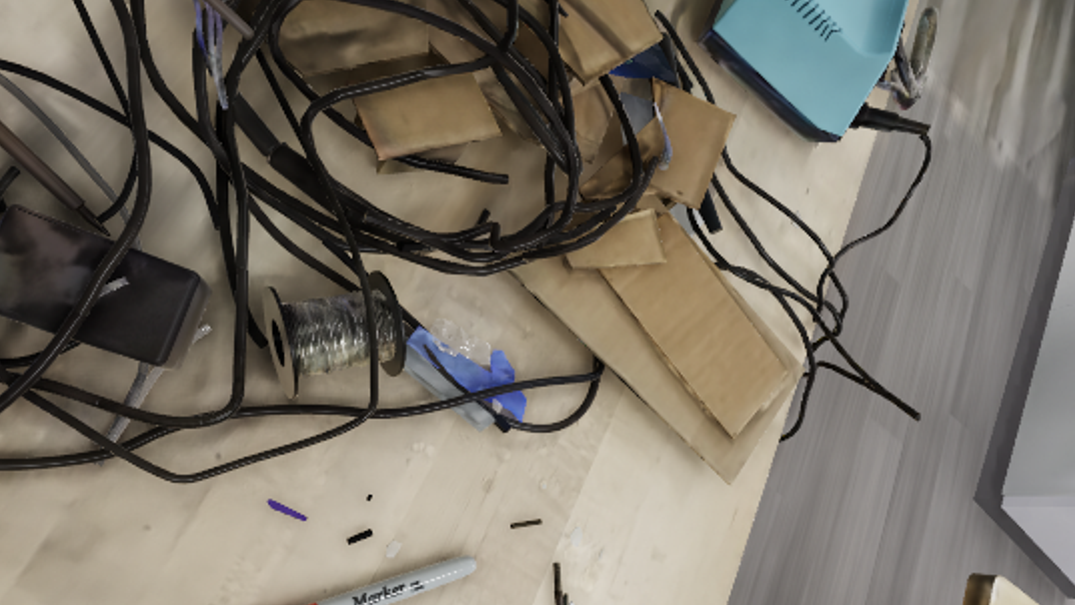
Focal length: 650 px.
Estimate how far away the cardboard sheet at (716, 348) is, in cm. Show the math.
Actual size ≈ 12.1 cm
Opposite edges: (650, 264), (760, 405)
Size in pixels = √((760 − 650)² + (405 − 264)²) = 179 px
Depth = focal length × actual size ÷ size in pixels = 650 × 12.1 ÷ 179 = 43.9 cm
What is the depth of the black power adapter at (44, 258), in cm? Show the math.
Actual size ≈ 4.5 cm
Opposite edges: (16, 320), (62, 220)
Size in pixels = √((62 − 16)² + (320 − 220)²) = 110 px
Depth = focal length × actual size ÷ size in pixels = 650 × 4.5 ÷ 110 = 26.6 cm
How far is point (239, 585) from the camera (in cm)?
31.3
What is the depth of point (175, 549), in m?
0.303
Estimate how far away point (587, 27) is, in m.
0.379
